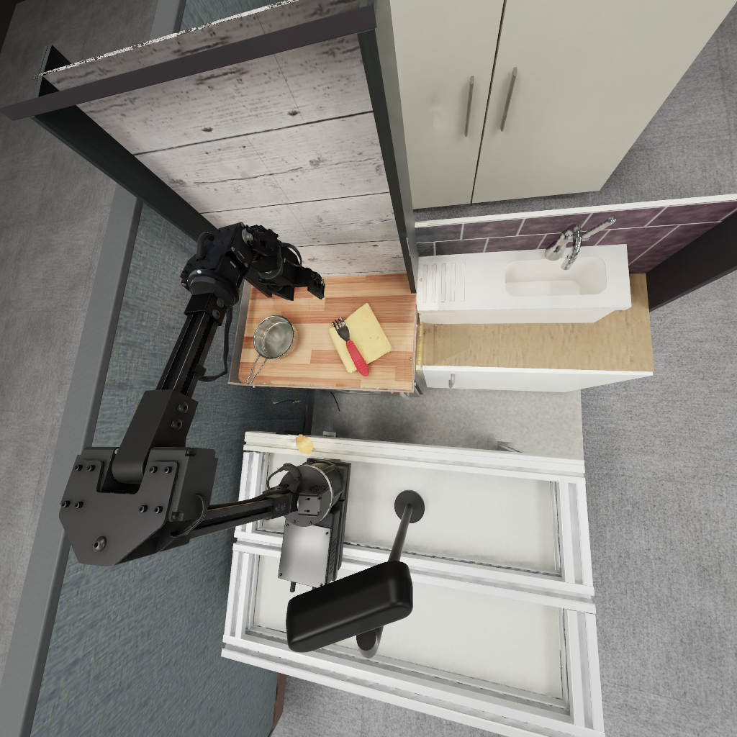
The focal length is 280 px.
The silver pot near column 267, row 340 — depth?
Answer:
25.7 inches
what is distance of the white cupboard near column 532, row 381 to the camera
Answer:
30.2 inches
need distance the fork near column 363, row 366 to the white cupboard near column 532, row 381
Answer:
19.5 inches
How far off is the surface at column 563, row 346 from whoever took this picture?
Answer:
24.4 inches
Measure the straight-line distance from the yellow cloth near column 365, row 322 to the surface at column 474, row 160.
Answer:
31.1 inches
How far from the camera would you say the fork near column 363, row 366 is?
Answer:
22.6 inches
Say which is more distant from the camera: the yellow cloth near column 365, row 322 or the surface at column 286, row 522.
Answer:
the yellow cloth near column 365, row 322
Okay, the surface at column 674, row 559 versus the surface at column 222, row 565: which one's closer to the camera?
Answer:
the surface at column 222, row 565
